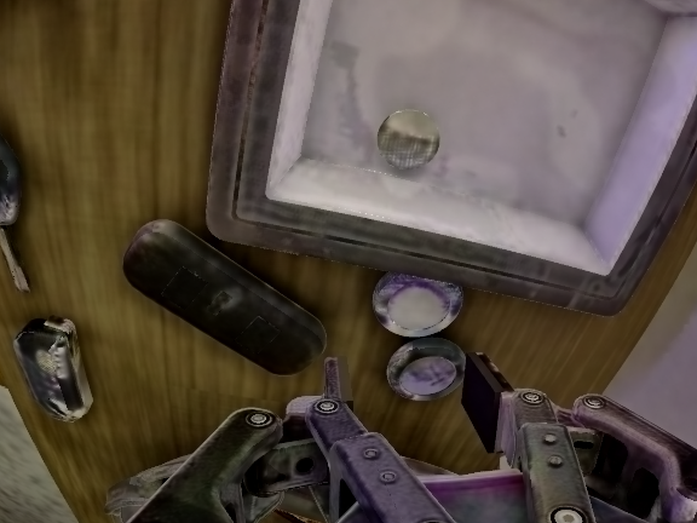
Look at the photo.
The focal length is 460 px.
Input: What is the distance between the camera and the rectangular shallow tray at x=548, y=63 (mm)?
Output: 137 mm
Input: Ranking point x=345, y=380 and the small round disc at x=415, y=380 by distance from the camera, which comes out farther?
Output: The small round disc at x=415, y=380
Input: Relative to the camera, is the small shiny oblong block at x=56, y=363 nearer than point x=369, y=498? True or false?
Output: False
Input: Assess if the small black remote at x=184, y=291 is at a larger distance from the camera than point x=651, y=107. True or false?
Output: True
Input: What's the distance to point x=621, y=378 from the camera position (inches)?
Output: 8.7 in
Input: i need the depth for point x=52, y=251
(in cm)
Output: 17.5 cm
